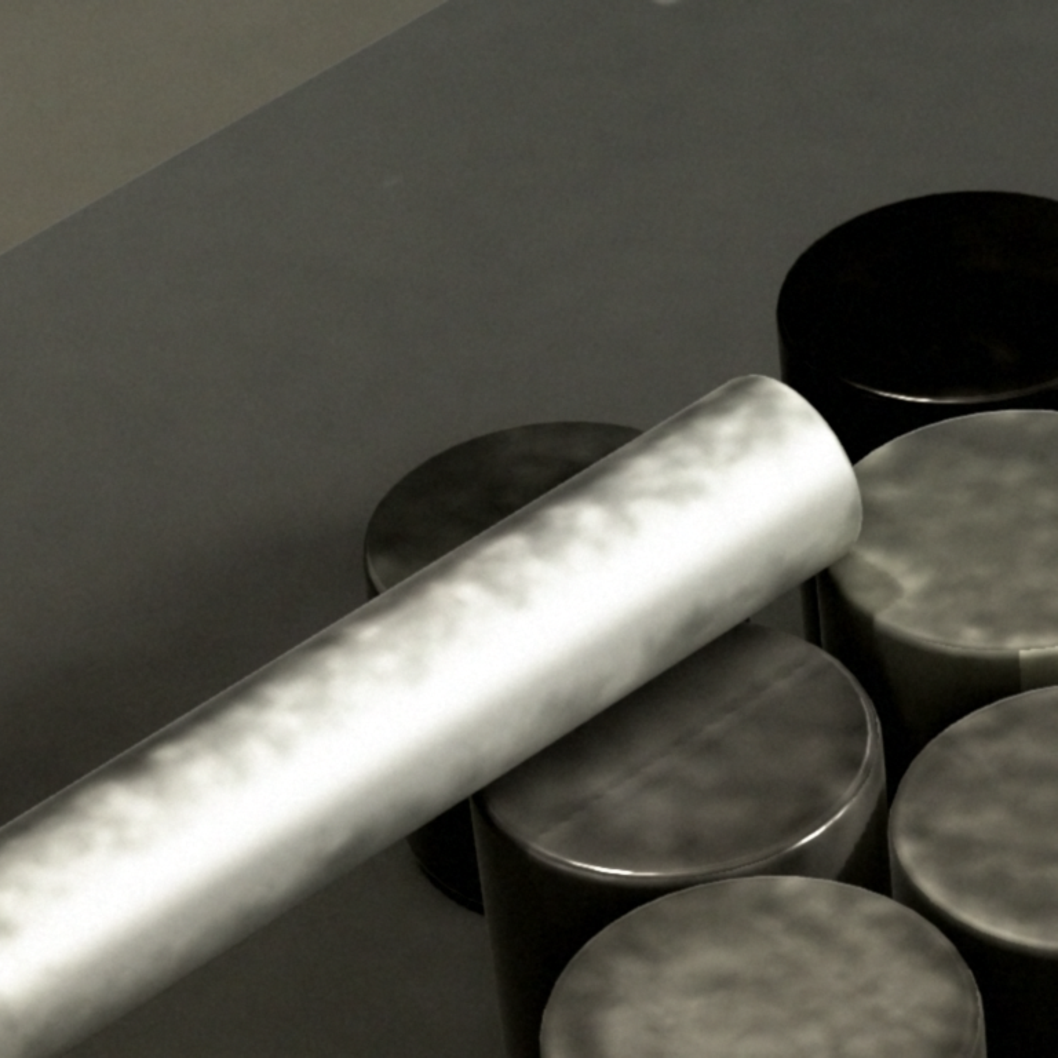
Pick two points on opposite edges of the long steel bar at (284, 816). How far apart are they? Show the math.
Actual size ≈ 2.2 cm
Edge pixels: (212, 698), (327, 887)
Size in pixels = √((327 - 212)² + (887 - 698)²) = 221 px
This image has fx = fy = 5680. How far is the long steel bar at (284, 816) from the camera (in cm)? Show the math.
Depth = focal length × actual size / size in pixels = 5680 × 2.2 / 221 = 56.5 cm
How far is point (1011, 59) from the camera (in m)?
0.777
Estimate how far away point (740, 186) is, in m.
0.760
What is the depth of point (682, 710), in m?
0.585
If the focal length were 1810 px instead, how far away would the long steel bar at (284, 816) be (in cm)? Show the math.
Depth = focal length × actual size / size in pixels = 1810 × 2.2 / 221 = 18.0 cm
